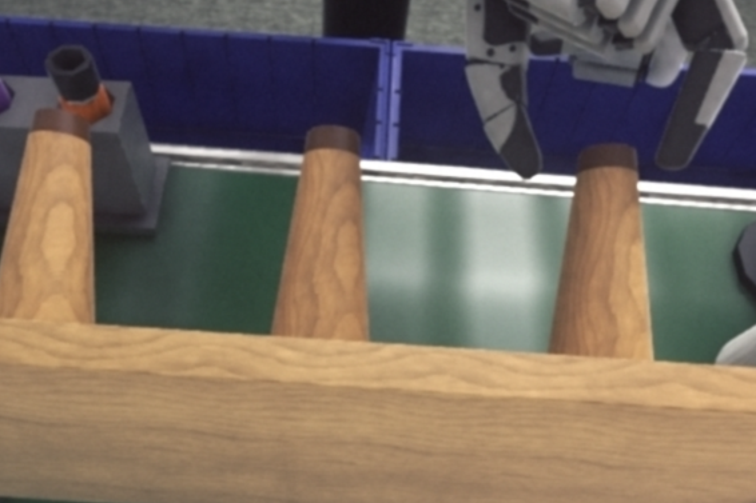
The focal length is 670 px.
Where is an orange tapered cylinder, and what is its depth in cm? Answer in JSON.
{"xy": [75, 62], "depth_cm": 37.8}
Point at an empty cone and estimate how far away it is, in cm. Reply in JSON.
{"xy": [607, 215], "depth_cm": 29.0}
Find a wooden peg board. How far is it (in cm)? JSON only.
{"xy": [432, 455], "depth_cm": 23.0}
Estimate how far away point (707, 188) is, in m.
0.490
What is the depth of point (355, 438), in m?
0.219
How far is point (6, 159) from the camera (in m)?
0.414
